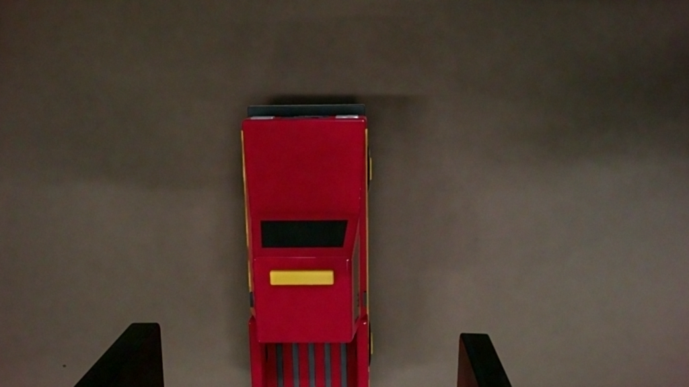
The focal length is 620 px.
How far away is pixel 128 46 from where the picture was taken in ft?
0.78

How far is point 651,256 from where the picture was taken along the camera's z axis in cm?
24.9

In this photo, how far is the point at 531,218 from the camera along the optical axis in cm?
24.7

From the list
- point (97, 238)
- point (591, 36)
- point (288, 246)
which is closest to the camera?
point (288, 246)

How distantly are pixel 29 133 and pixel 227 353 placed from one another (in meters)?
0.12

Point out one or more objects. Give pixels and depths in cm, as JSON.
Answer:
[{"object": "red toy car", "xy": [286, 184], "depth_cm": 22.0}]

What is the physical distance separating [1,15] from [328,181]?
0.14 m

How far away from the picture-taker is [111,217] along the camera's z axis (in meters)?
0.25

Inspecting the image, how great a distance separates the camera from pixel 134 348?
139 mm

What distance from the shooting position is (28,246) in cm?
25.5

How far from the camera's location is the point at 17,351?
0.871ft

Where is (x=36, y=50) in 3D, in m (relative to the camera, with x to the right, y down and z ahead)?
(-0.117, -0.055, 0.238)

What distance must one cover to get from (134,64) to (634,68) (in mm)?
188

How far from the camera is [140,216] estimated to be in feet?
0.82

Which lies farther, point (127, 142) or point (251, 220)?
point (127, 142)

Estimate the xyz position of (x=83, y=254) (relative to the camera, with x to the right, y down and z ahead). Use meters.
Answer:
(-0.107, 0.025, 0.255)

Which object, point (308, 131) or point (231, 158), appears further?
point (231, 158)

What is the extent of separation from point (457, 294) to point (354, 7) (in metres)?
0.12
